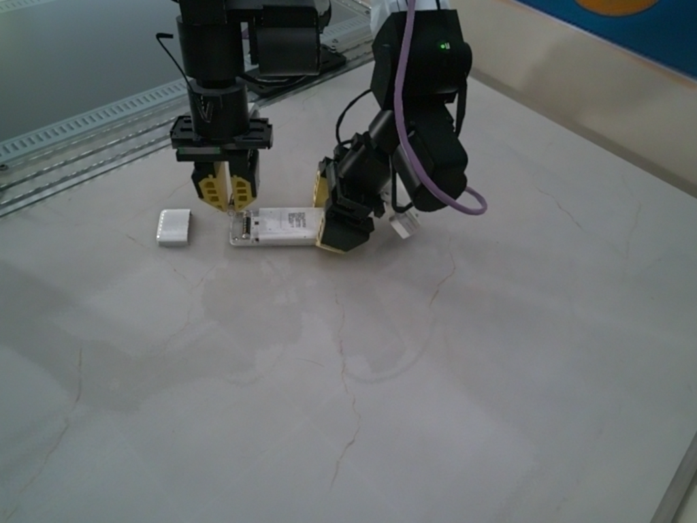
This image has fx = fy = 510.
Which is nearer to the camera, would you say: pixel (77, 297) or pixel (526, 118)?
pixel (77, 297)

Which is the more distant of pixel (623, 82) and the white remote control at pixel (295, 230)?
pixel (623, 82)

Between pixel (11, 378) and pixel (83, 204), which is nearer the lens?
pixel (11, 378)

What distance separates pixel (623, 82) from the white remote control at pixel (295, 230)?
approximately 60.8 centimetres

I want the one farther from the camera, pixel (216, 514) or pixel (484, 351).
pixel (484, 351)

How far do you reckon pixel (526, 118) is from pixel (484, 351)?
approximately 49.7 centimetres

